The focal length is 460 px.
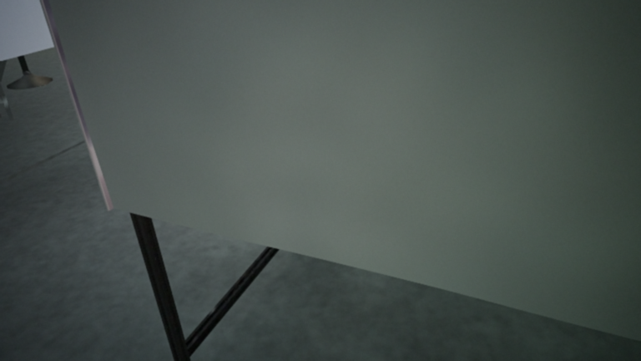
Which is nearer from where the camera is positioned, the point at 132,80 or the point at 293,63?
the point at 293,63

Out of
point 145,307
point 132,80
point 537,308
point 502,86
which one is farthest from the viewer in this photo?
point 145,307

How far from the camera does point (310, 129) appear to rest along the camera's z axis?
26.59 inches

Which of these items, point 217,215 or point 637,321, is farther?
point 217,215

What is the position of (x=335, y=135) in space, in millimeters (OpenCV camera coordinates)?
(21, -65, 663)

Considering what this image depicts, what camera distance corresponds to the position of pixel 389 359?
140.9 centimetres

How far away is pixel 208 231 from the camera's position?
0.90 m

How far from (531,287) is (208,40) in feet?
1.95

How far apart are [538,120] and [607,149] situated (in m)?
0.08

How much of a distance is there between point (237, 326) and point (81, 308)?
593 mm

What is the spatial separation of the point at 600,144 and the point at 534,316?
1.20 m

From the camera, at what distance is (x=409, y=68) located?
1.874ft

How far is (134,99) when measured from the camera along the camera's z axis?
798 mm

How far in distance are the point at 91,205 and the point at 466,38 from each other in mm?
2213

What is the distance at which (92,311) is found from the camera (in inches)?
64.67

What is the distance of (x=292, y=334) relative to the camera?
4.956 feet

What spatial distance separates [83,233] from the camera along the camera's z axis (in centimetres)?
207.3

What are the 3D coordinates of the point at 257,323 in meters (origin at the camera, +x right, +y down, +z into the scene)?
(-0.214, 0.487, 1.558)

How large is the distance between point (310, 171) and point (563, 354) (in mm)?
1154

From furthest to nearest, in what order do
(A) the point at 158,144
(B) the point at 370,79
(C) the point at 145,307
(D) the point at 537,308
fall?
(C) the point at 145,307
(A) the point at 158,144
(D) the point at 537,308
(B) the point at 370,79

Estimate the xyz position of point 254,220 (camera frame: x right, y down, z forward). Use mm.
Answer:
(-120, 72, 829)

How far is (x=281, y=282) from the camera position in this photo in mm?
1732
